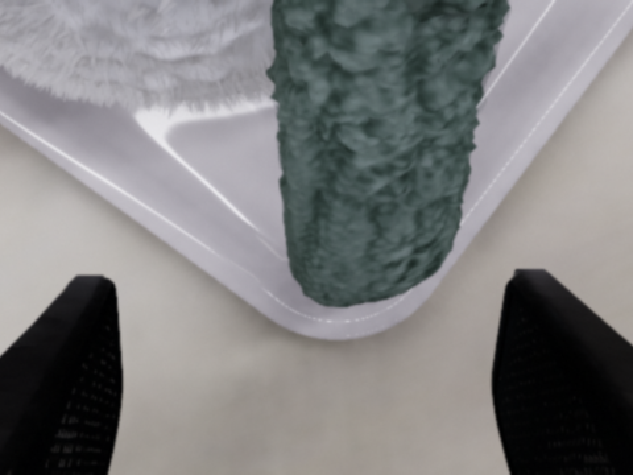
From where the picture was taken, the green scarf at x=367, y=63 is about 12cm away.
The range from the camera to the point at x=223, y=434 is 26cm.
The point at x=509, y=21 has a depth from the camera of 25cm.
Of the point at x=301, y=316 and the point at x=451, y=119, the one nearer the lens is the point at x=451, y=119.
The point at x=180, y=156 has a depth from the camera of 25cm.
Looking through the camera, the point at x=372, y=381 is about 26cm away.
